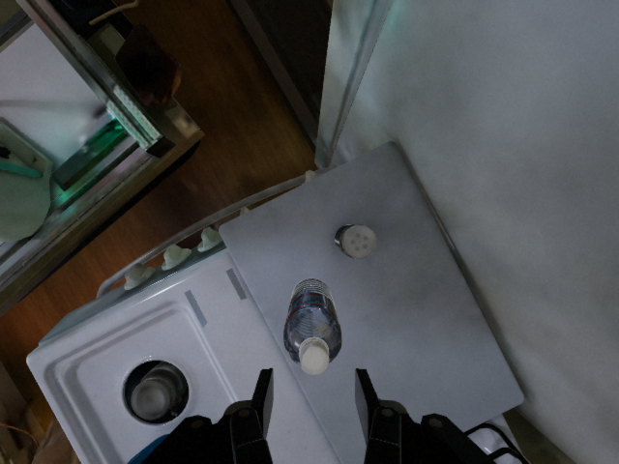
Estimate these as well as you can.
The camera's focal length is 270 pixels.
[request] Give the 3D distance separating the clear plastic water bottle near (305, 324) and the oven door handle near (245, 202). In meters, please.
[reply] 0.369 m.
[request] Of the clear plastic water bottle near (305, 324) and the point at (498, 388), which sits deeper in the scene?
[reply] The point at (498, 388).
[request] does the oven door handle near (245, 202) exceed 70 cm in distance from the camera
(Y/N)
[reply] N.
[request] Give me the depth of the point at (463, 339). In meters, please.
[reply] 0.407 m.
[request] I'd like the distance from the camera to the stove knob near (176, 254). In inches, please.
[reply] 18.1 in.
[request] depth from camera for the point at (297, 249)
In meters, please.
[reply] 0.402 m.
